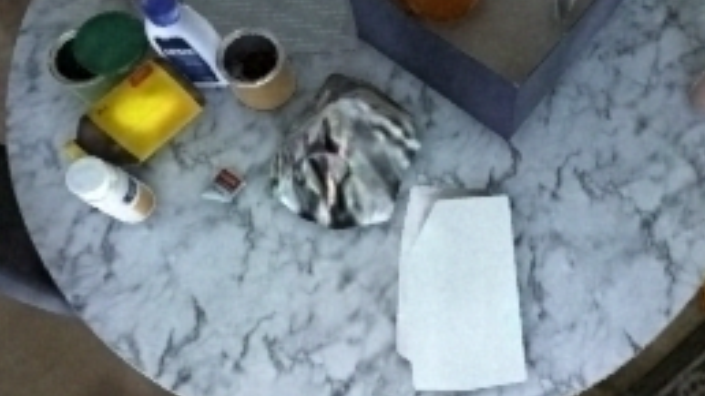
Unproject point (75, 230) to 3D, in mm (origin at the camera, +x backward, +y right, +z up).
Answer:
(-738, -336, -46)

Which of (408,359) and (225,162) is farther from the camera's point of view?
(225,162)

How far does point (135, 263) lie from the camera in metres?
0.708

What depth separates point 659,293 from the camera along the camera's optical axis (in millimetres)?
566

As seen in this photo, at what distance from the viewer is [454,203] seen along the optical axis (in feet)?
2.119

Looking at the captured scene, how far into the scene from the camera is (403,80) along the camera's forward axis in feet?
2.414

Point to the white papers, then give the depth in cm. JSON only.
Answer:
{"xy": [446, 269], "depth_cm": 61.9}

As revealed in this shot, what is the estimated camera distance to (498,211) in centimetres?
62.9

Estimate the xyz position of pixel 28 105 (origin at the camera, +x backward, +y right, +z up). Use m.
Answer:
(-0.819, -0.416, 0.117)

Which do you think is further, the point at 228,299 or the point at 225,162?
the point at 225,162

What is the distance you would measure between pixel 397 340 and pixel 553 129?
348 mm

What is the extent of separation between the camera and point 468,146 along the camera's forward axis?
0.683 meters

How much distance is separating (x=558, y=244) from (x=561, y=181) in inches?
3.42

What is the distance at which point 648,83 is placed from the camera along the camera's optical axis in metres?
0.668

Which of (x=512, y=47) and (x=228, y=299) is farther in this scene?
(x=512, y=47)

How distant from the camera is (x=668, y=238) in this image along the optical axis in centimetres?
58.7

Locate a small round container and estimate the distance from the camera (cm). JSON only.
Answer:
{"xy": [258, 91], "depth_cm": 71.0}

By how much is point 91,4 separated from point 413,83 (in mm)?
477

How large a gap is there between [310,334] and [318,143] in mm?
237
